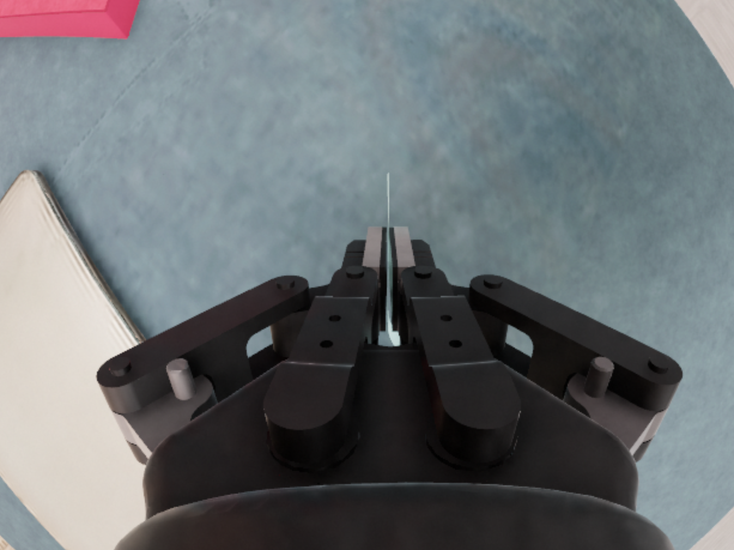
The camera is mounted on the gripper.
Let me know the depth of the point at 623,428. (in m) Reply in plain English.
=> From the lens, the point at 623,428 is about 0.069 m away.
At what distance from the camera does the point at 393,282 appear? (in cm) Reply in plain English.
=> From where the picture was taken, the point at 393,282 is about 12.4 cm away.
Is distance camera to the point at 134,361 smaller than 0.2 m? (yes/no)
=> yes
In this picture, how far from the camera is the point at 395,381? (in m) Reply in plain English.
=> Measured from the camera, the point at 395,381 is 0.077 m away.
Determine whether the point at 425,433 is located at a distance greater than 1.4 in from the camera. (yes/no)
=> yes
